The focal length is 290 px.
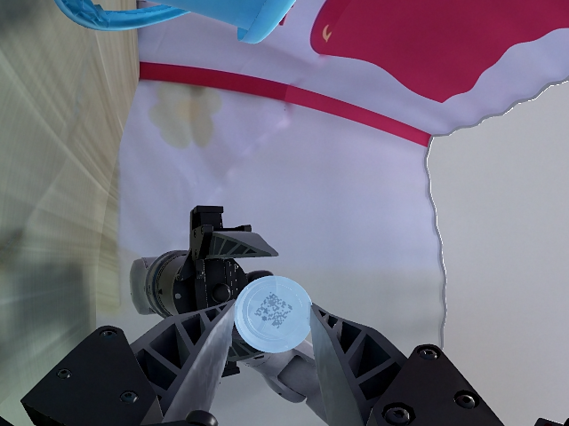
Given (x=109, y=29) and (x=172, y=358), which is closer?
(x=172, y=358)

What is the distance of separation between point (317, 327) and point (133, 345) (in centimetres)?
6.0

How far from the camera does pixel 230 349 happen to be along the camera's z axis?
0.176 metres

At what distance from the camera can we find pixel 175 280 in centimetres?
20.6

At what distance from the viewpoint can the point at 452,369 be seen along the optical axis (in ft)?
0.155

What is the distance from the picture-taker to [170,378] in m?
0.056

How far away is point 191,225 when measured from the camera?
0.736ft

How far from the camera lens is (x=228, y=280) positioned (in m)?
0.222

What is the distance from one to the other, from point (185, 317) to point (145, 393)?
0.045 meters

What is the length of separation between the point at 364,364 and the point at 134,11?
0.762 ft

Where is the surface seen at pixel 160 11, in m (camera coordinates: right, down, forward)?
(-0.088, -0.144, 0.154)

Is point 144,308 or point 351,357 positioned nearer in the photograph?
point 351,357

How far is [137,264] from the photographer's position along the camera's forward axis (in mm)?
312

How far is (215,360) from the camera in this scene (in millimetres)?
78

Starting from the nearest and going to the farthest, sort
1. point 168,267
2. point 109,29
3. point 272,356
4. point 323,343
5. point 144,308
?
point 323,343, point 109,29, point 168,267, point 144,308, point 272,356

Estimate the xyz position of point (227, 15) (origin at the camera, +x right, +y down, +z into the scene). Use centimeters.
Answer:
(-2.8, -9.6, 11.4)

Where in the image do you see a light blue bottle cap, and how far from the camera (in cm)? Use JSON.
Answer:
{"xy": [268, 314], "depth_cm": 12.1}

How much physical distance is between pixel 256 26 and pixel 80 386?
134mm
